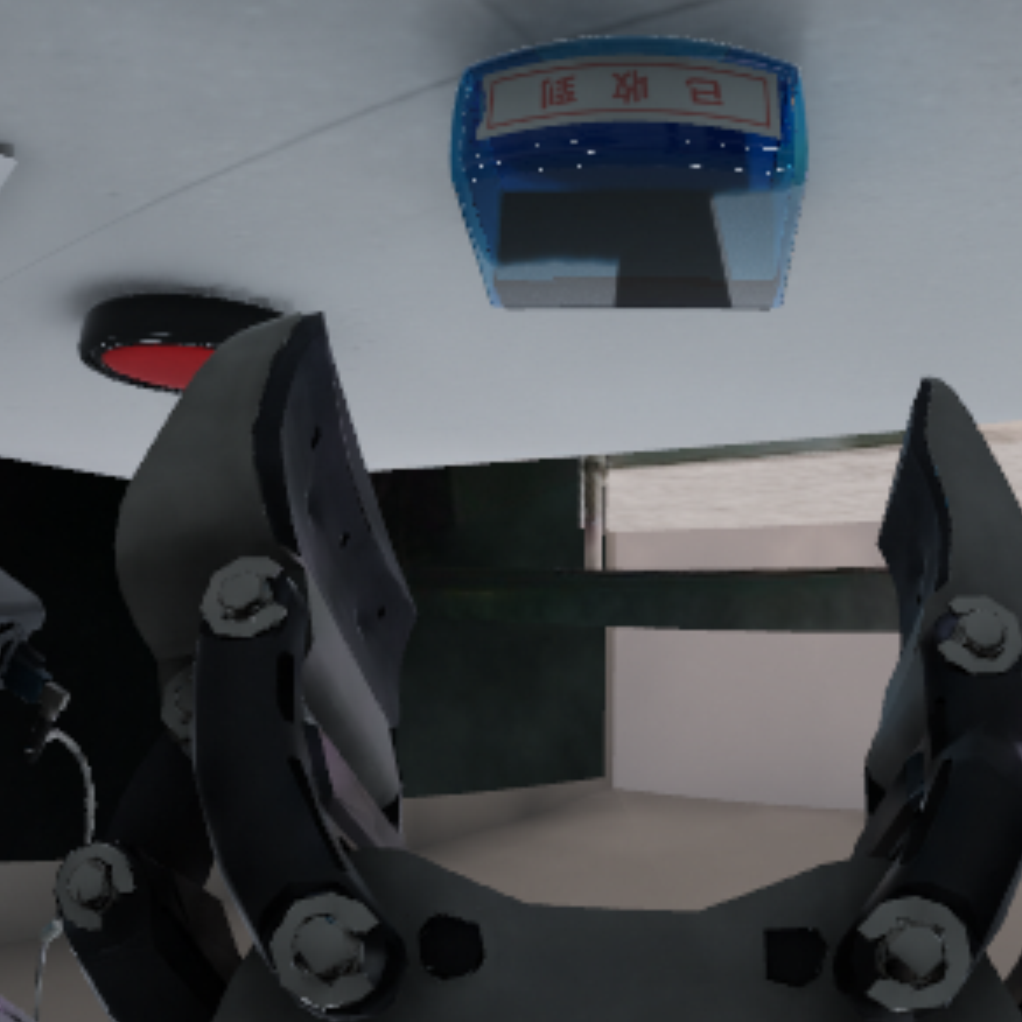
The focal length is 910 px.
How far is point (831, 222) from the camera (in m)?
0.167
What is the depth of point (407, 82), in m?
0.119
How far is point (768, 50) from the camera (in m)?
0.112
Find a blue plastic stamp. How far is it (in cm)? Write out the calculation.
Location: (642, 120)
Edge pixels: (451, 169), (808, 174)
Span in pixels = sqrt((808 - 451)^2 + (174 - 169)^2) = 357 px
Actual span ≈ 4.4 cm
Depth = focal length * actual span / span in pixels = 910 * 4.4 / 357 = 11.2 cm
